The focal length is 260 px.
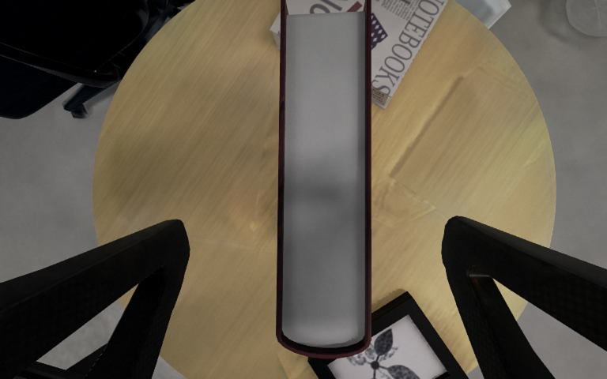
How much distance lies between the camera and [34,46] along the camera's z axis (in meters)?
0.648

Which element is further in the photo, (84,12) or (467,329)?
(84,12)

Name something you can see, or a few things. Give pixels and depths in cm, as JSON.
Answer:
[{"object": "dark red hardcover book", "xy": [306, 294], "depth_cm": 11.8}]

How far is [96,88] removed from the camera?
1.028 m

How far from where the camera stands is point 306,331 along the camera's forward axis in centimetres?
11.8

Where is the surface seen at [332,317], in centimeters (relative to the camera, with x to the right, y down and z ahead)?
(1.3, 5.8, 11.7)

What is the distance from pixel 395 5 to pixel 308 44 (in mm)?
252

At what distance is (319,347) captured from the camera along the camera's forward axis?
0.117 m

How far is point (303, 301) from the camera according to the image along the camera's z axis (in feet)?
0.388

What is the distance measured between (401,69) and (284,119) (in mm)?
239

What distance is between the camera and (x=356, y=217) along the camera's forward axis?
0.118 m

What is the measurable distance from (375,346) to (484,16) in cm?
87.8

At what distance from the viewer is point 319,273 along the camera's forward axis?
0.388 ft

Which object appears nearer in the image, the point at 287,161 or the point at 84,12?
the point at 287,161

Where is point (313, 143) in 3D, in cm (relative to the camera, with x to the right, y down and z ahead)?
(0.5, -2.2, 12.1)

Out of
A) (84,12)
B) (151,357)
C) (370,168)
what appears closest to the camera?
(151,357)

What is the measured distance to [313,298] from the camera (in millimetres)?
118

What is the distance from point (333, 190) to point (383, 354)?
0.289 meters
